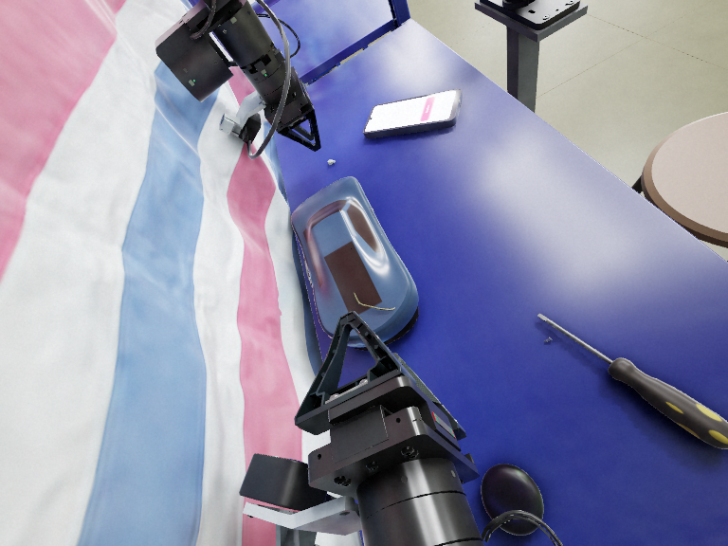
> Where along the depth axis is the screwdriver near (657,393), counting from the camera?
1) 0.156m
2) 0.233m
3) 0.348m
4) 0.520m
2)
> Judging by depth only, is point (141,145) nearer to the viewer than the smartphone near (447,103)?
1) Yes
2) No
1)
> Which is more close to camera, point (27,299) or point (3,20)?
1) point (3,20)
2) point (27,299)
2)
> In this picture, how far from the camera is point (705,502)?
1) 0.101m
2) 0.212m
2)
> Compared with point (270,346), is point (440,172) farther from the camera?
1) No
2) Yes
2)
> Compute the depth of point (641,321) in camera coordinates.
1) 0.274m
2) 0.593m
1)
